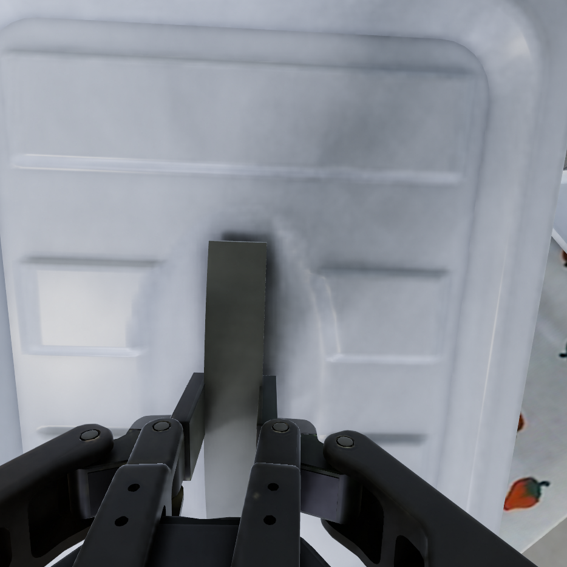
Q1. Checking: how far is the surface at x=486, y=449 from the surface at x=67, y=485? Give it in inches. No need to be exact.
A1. 6 in

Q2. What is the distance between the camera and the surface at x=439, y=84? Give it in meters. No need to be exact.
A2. 0.14 m

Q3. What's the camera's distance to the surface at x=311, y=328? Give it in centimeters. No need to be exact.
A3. 16 cm

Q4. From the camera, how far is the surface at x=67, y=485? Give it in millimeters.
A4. 110 mm

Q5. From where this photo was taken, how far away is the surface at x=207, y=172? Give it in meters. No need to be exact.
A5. 0.15 m

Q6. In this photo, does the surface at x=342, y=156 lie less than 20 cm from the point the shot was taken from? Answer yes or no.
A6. Yes

